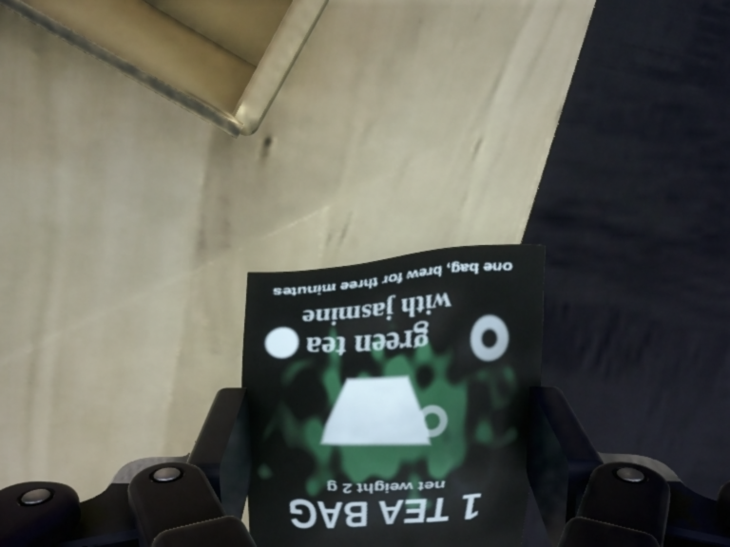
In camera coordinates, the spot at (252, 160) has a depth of 25.0 centimetres.
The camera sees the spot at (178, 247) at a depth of 25.9 centimetres.
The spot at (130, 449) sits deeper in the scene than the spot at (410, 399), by 12.6 centimetres.
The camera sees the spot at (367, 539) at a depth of 17.7 centimetres.
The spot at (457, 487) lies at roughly 17.1 centimetres from the camera.
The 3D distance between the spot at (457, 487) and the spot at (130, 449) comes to 16.1 centimetres.
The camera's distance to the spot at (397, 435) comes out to 16.5 centimetres.
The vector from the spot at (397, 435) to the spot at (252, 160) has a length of 12.0 centimetres.
